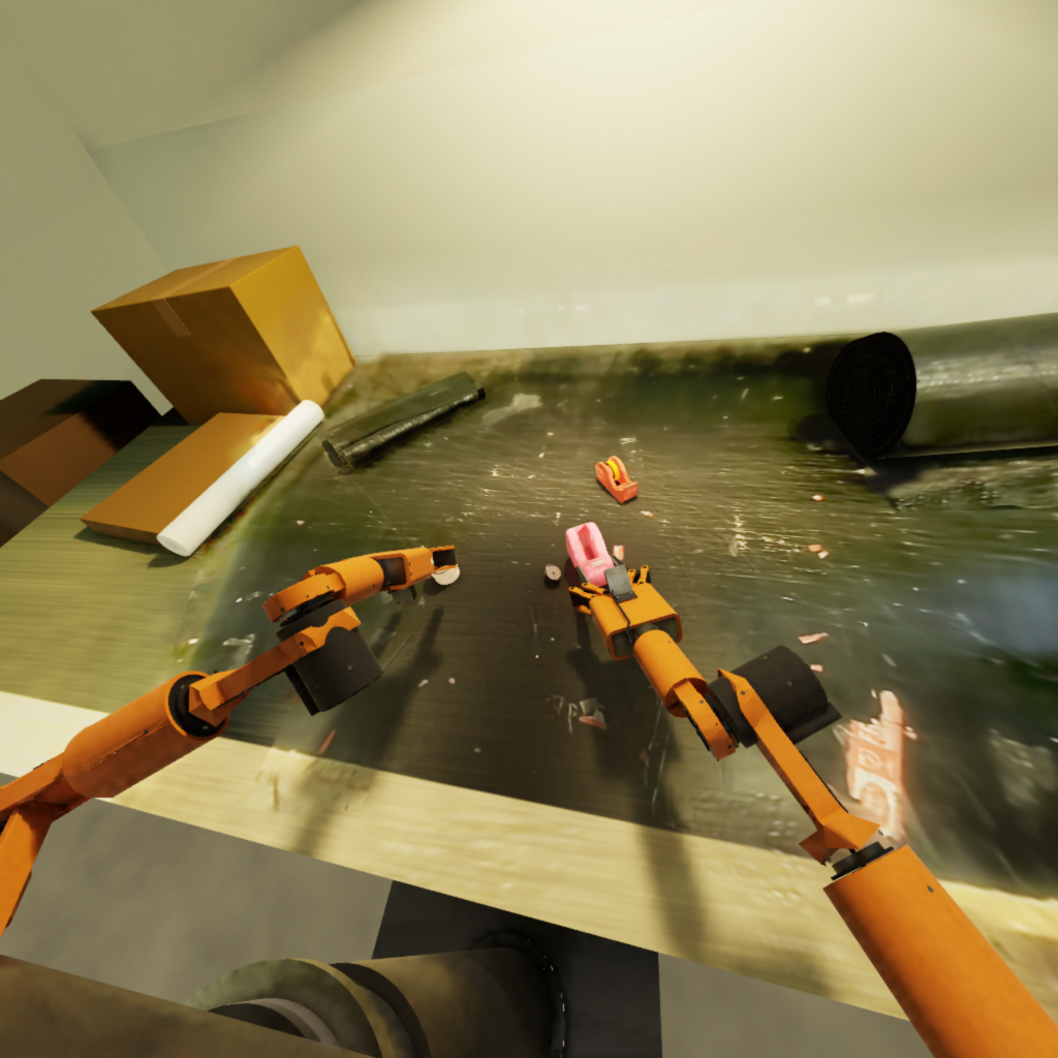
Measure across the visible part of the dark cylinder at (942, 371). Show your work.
Real span: about 20.5 cm
Edges: (939, 325), (948, 453)
Span in the image = sqrt((948 - 939)^2 + (453 - 325)^2) = 128 px
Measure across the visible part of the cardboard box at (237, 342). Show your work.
Real span: about 52.2 cm
Edges: (154, 385), (325, 299)
Span in the image = sqrt((325 - 154)^2 + (385 - 299)^2) = 191 px
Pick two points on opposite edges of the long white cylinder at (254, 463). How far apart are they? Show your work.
Real span: about 48.7 cm
Edges: (169, 549), (315, 403)
Span in the image = sqrt((315 - 169)^2 + (549 - 403)^2) = 206 px
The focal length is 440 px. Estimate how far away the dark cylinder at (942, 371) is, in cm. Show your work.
Distance = focal length * real span / span in the image = 440 * 20.5 / 128 = 70.5 cm
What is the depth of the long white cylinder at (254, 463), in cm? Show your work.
Distance = focal length * real span / span in the image = 440 * 48.7 / 206 = 104.0 cm
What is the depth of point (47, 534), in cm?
103.3
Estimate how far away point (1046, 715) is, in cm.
49.7
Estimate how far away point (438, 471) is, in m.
0.97
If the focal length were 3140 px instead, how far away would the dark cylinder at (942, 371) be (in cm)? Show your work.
Distance = focal length * real span / span in the image = 3140 * 20.5 / 128 = 502.9 cm
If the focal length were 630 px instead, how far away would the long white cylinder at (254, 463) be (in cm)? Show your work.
Distance = focal length * real span / span in the image = 630 * 48.7 / 206 = 148.9 cm
